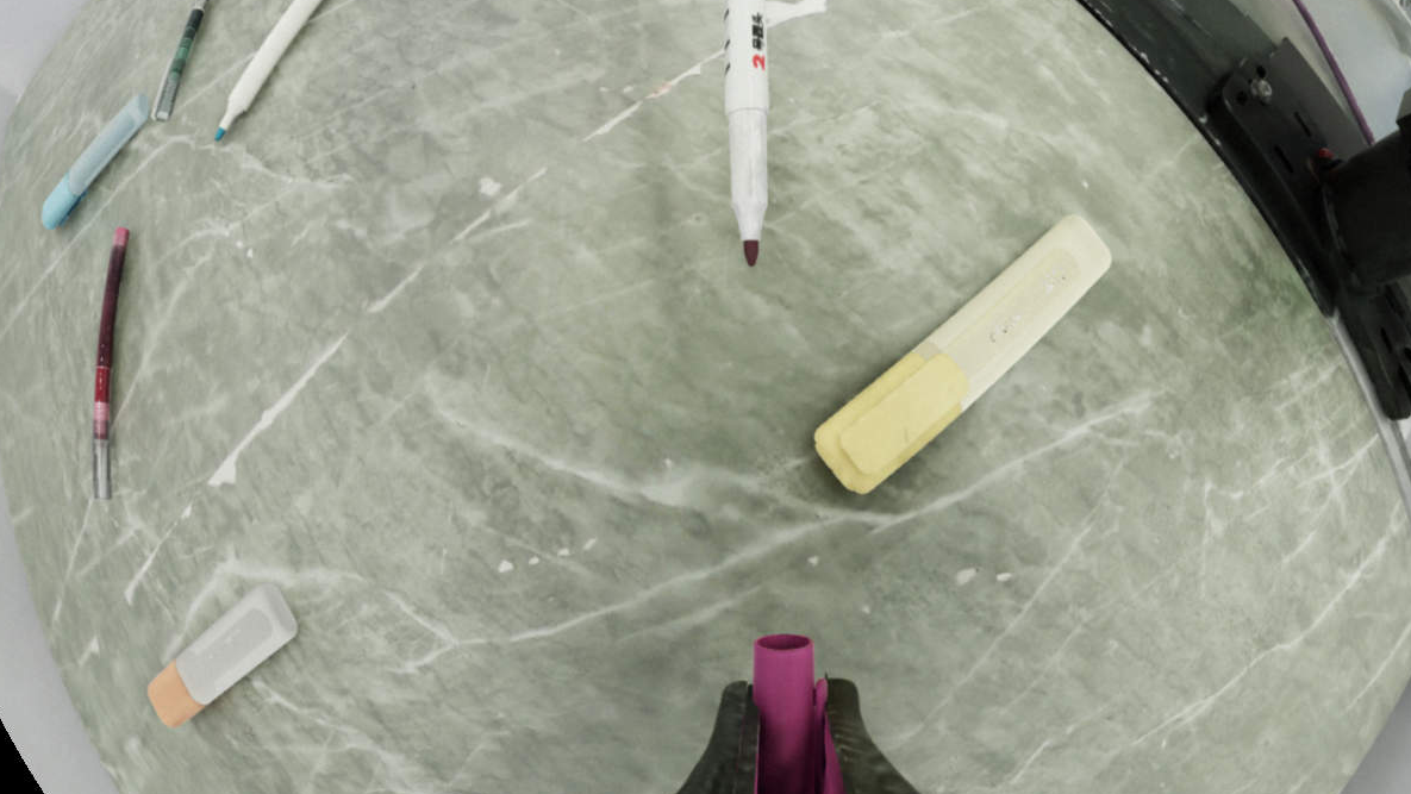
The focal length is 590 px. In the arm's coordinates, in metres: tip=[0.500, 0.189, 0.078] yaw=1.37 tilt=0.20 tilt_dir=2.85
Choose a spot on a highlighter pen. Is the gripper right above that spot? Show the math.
Highlighter pen: pixel (218, 655)
Where the gripper would land: (773, 640)
Error right in the picture: about -0.214 m
Error up in the picture: about -0.036 m
Picture right, in the arm's axes = (cos(yaw), sin(yaw)) = (cos(1.37), sin(1.37)) = (0.199, 0.980)
Picture up, in the arm's axes = (-sin(yaw), cos(yaw)) = (-0.980, 0.199)
Move = error right * picture right + error up * picture up = -0.214 * (0.199, 0.980) + (-0.036) * (-0.980, 0.199) = (-0.007, -0.217) m
New position = tip + move = (0.500, 0.189) + (-0.007, -0.217) = (0.493, -0.028) m
Length of the move = sqrt((-0.007)^2 + (-0.217)^2) = 0.217 m
Lined up (within 0.02 m)? 0.217 >= 0.02, so no
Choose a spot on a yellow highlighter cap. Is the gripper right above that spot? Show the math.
Yellow highlighter cap: pixel (868, 429)
Where the gripper would land: (773, 640)
Error right in the picture: about 0.025 m
Error up in the picture: about 0.065 m
Picture right, in the arm's axes = (cos(yaw), sin(yaw)) = (cos(1.37), sin(1.37)) = (0.199, 0.980)
Picture up, in the arm's axes = (-sin(yaw), cos(yaw)) = (-0.980, 0.199)
Move = error right * picture right + error up * picture up = 0.025 * (0.199, 0.980) + 0.065 * (-0.980, 0.199) = (-0.059, 0.037) m
New position = tip + move = (0.500, 0.189) + (-0.059, 0.037) = (0.441, 0.226) m
Length of the move = sqrt((-0.059)^2 + 0.037^2) = 0.070 m
Lined up (within 0.02 m)? 0.070 >= 0.02, so no
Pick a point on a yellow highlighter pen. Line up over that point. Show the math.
Yellow highlighter pen: pixel (1059, 252)
Where the gripper would land: (773, 640)
Error right in the picture: about 0.093 m
Error up in the picture: about 0.119 m
Picture right, in the arm's axes = (cos(yaw), sin(yaw)) = (cos(1.37), sin(1.37)) = (0.199, 0.980)
Picture up, in the arm's axes = (-sin(yaw), cos(yaw)) = (-0.980, 0.199)
Move = error right * picture right + error up * picture up = 0.093 * (0.199, 0.980) + 0.119 * (-0.980, 0.199) = (-0.098, 0.115) m
New position = tip + move = (0.500, 0.189) + (-0.098, 0.115) = (0.402, 0.304) m
Length of the move = sqrt((-0.098)^2 + 0.115^2) = 0.151 m
Lined up before moving (within 0.02 m)? 0.151 >= 0.02, so no
